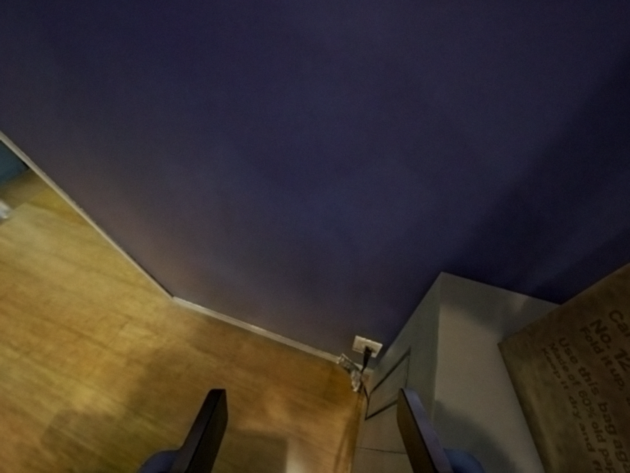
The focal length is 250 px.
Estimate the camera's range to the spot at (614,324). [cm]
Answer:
18.8
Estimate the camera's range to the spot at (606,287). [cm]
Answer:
19.0
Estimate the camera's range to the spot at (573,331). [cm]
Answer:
21.8
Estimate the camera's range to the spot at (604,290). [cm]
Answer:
19.2
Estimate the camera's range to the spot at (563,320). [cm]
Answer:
22.6
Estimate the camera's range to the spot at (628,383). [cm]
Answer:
18.1
